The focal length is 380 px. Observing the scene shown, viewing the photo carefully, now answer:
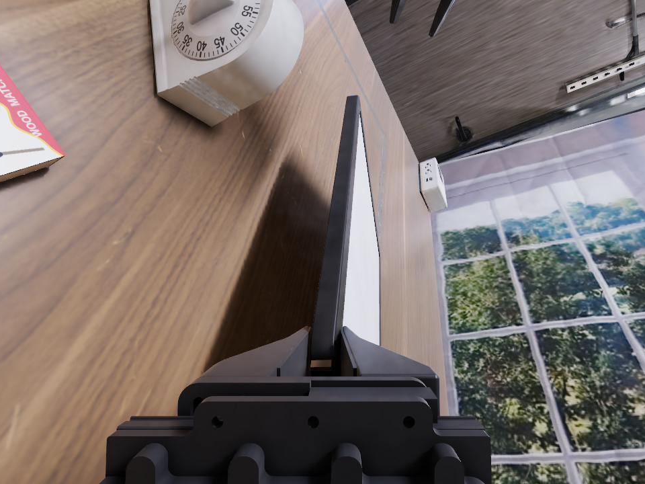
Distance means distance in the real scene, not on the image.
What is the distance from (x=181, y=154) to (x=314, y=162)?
0.645 feet

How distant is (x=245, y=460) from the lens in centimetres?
7.5

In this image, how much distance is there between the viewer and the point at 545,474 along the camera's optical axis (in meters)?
0.476

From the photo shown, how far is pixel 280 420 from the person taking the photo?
81 millimetres

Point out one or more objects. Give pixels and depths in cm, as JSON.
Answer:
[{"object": "white box", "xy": [429, 183], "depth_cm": 91.2}, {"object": "whiteboard", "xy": [352, 238], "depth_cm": 23.8}]

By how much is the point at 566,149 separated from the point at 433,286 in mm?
563

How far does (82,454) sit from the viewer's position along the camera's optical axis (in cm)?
15.1

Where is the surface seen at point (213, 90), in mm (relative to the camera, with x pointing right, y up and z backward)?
(-68, 96, -246)

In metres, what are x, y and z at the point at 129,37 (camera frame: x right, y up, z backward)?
(-0.116, 0.123, -0.237)

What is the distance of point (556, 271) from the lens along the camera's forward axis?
27.29 inches

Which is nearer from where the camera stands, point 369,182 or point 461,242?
point 369,182

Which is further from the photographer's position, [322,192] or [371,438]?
[322,192]

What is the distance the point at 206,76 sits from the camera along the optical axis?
233 mm

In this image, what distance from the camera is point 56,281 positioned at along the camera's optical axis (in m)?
0.161

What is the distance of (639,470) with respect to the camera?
437 mm

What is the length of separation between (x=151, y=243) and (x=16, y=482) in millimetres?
109

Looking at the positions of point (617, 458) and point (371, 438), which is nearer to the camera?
point (371, 438)

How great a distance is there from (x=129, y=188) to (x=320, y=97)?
1.156 ft
